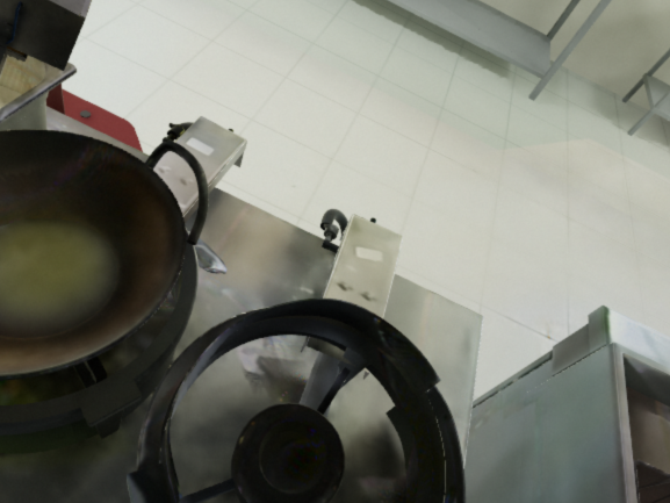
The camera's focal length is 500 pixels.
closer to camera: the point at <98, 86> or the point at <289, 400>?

The point at <289, 400> is nearer.

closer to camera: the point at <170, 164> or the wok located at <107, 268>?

The wok located at <107, 268> is nearer.

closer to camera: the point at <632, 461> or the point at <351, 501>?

The point at <351, 501> is nearer.

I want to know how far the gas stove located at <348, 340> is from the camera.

About 0.590 metres from the camera.

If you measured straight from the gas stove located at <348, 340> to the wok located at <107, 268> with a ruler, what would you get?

roughly 0.283 metres

